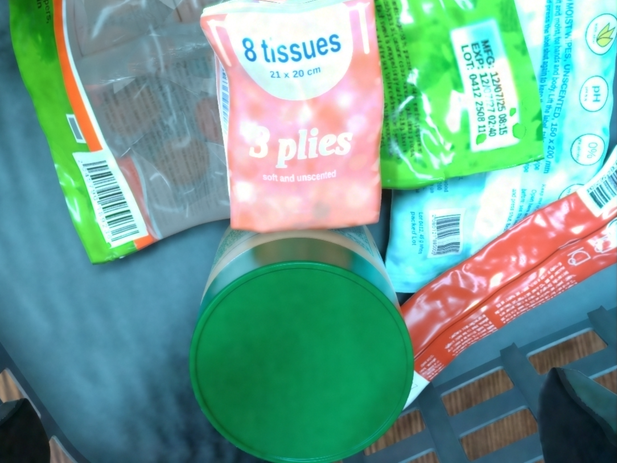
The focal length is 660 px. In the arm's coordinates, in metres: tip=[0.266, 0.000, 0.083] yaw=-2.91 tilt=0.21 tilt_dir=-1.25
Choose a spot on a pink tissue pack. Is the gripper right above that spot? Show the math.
Pink tissue pack: pixel (329, 125)
Going straight down, the gripper lands at: (282, 220)
Error right in the image ~ 0.015 m
Error up in the image ~ 0.030 m
Image right, in the arm's axes = (cos(yaw), sin(yaw)) = (cos(-2.91), sin(-2.91)) = (-0.973, -0.230)
Image up, in the arm's axes = (-sin(yaw), cos(yaw)) = (0.230, -0.973)
Move = error right * image right + error up * image up = 0.015 * (-0.973, -0.230) + 0.030 * (0.230, -0.973) = (-0.008, -0.033) m
New position = tip + move = (0.266, 0.000) + (-0.008, -0.033) = (0.258, -0.033) m
Distance to move = sqrt((-0.008)**2 + (-0.033)**2) = 0.034 m
Lined up (within 0.02 m)? 0.034 >= 0.02, so no
